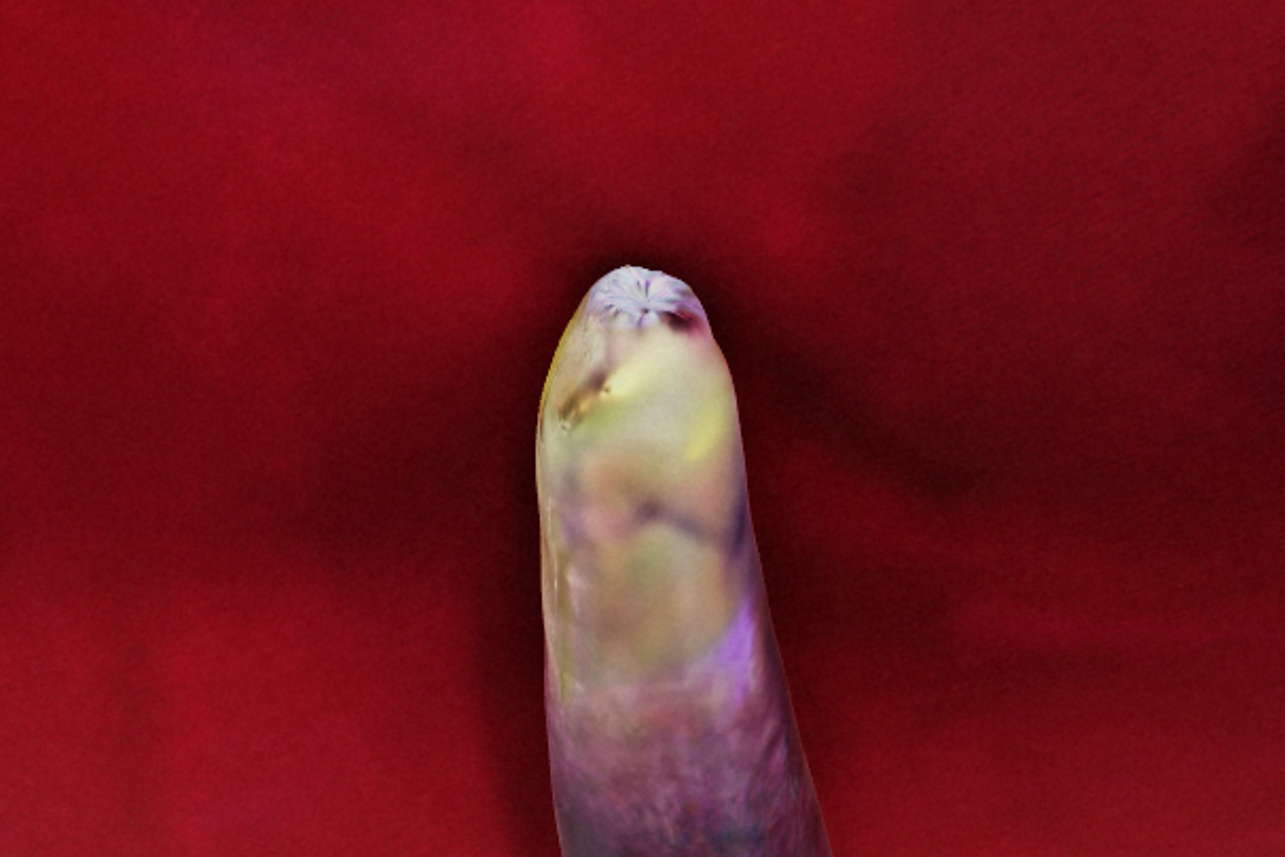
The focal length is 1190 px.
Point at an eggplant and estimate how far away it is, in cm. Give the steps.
Location: (644, 748)
Opposite edges: (546, 703), (781, 653)
Size in pixels = sqrt((781 - 546)^2 + (703 - 653)^2) = 240 px
Actual size ≈ 3.3 cm
Distance from the camera = focal length * actual size / size in pixels = 1190 * 3.3 / 240 = 16.4 cm
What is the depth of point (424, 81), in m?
0.142
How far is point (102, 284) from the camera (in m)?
0.164
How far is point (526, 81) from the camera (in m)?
0.141
